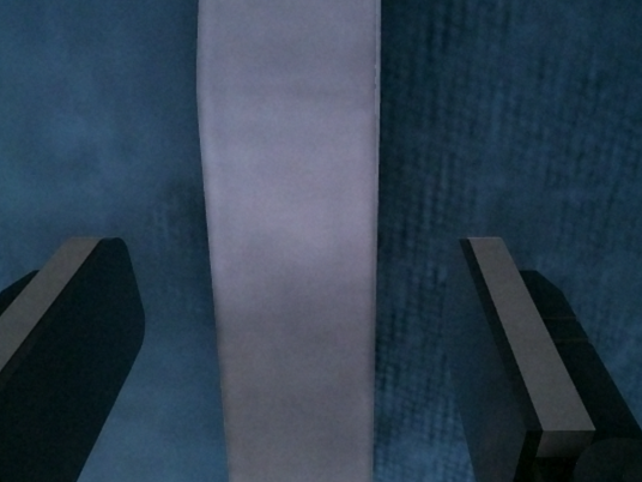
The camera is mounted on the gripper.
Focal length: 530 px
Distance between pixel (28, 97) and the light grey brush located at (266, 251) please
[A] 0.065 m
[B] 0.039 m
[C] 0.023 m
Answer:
A
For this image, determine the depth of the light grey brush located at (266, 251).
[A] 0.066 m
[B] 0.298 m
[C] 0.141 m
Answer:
A
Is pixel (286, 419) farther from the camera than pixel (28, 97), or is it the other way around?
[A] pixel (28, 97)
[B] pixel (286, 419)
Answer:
A
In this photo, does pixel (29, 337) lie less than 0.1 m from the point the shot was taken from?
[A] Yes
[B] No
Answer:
A
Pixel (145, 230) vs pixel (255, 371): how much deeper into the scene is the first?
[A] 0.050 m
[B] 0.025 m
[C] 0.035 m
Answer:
C
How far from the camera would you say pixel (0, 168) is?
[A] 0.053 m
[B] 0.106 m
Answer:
B
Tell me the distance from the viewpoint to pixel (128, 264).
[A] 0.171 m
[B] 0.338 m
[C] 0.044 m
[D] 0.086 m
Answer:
D
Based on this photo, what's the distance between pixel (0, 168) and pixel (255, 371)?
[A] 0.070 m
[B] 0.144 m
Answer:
A
